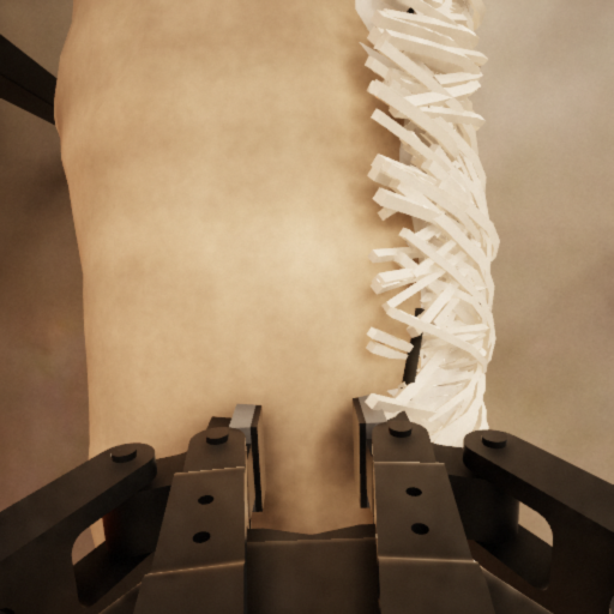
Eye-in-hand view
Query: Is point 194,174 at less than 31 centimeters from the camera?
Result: Yes
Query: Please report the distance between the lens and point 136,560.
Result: 10 centimeters
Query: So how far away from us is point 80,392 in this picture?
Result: 62 centimeters
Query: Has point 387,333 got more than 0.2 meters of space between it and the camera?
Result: No
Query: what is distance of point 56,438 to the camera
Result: 63 centimeters
